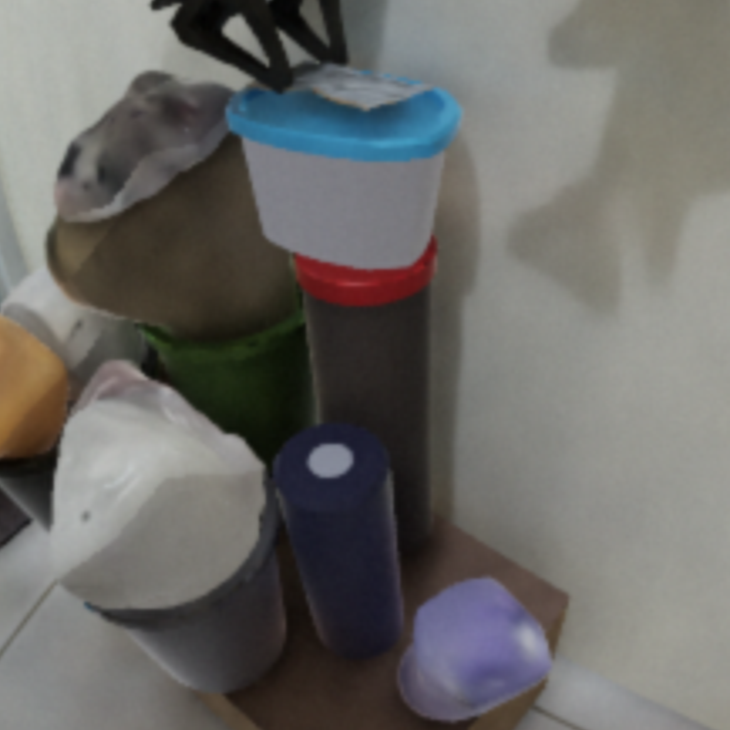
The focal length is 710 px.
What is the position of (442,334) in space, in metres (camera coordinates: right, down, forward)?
(0.061, -0.024, 0.563)

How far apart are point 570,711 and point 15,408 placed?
1.971ft

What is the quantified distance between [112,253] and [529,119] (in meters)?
0.274

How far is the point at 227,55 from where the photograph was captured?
0.395 meters

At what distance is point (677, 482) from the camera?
1.568 ft

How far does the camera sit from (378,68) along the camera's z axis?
1.532 feet

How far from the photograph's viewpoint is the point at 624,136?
37.3 centimetres

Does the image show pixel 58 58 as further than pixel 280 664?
Yes

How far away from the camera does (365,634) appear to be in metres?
0.509

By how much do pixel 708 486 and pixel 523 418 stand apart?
15.7 centimetres

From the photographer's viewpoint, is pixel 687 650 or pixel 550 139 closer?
pixel 550 139

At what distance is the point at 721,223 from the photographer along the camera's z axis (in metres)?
0.358

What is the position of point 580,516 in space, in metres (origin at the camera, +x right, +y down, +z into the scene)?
(0.180, 0.129, 0.569)

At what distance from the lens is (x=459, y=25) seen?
407 mm

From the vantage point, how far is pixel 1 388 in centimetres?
50.0

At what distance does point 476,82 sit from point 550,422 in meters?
0.263
